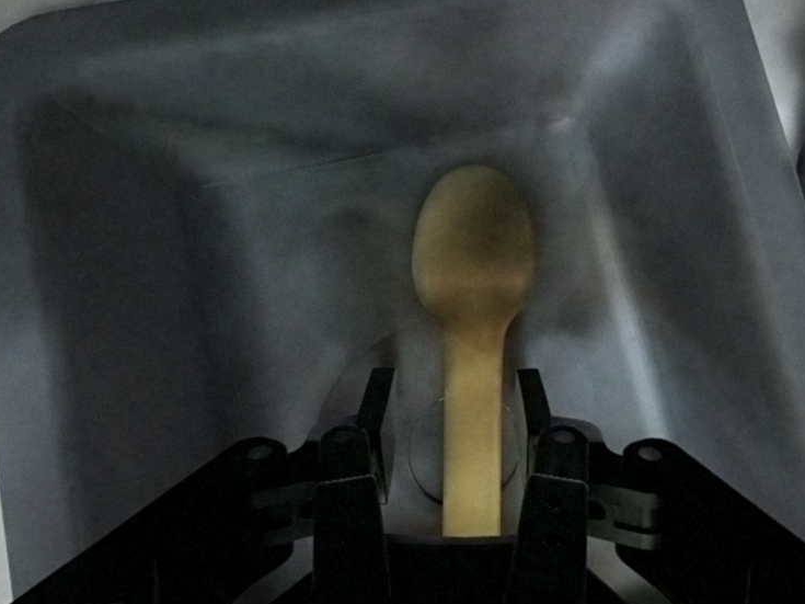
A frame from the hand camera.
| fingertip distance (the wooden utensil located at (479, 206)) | 0.065 m |
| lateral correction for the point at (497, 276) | Right |
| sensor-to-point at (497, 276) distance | 0.191 m |
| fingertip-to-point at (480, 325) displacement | 0.008 m right, 0.018 m up, 0.015 m forward |
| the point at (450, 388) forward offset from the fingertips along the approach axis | 0.006 m |
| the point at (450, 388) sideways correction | 0.002 m left |
